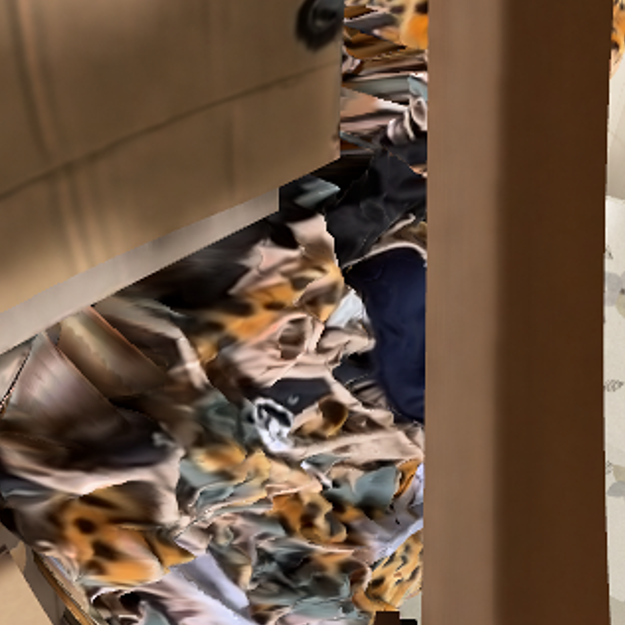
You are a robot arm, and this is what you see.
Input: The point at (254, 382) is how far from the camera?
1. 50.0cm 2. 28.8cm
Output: 2. 28.8cm
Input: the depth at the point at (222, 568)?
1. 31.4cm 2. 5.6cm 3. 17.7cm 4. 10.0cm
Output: 1. 31.4cm
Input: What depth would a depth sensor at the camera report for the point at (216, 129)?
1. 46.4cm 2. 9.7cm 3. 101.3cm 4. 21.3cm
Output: 4. 21.3cm
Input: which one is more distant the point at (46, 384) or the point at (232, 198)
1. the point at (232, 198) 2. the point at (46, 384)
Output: 2. the point at (46, 384)
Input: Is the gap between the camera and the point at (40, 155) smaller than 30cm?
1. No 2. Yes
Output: 2. Yes
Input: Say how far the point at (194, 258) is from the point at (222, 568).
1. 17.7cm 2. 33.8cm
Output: 1. 17.7cm
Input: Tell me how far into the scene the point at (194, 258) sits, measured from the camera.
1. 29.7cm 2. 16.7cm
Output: 1. 29.7cm
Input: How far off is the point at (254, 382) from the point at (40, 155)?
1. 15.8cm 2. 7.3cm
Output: 1. 15.8cm
